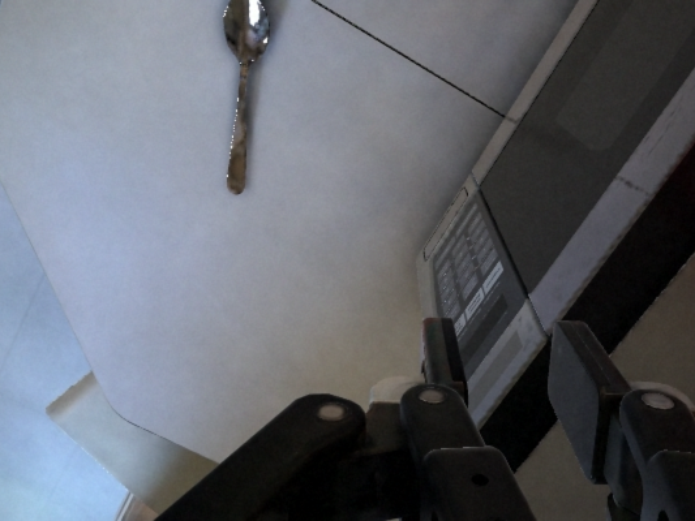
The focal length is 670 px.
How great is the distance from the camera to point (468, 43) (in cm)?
53.1

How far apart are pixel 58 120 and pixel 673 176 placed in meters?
0.492

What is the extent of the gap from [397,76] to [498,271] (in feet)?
0.750

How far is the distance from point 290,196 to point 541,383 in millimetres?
338

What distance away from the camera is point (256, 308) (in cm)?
63.2

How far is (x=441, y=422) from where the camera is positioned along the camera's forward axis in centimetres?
11.3

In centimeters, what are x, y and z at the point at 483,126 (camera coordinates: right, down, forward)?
(11.3, -11.1, 55.6)

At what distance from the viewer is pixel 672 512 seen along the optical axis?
0.091m

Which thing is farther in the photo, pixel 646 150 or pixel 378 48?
pixel 378 48

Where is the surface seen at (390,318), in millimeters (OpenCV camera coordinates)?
(41, 55, 629)

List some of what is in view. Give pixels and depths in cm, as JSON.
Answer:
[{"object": "silver spoon", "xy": [236, 18], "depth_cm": 52.1}]

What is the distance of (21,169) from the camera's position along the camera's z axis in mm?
590

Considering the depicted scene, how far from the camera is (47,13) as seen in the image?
53.8 cm

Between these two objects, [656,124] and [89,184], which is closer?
[656,124]

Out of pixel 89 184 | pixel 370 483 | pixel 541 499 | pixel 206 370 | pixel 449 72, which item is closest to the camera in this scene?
pixel 370 483

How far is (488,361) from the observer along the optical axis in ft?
1.094

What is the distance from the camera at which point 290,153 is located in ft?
1.878

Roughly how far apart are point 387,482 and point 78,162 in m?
0.539
